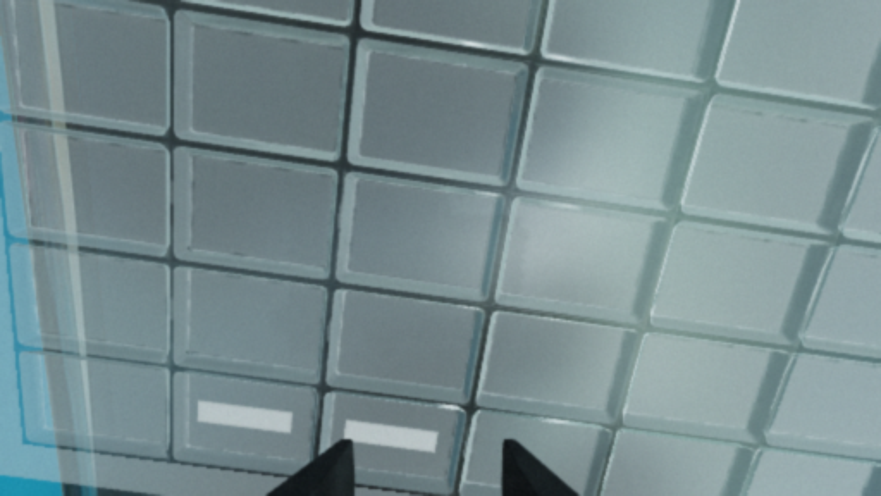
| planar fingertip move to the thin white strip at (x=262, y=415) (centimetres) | 4.7 to the left and 0.1 up |
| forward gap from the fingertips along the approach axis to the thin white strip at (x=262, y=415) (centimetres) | 1.7 |
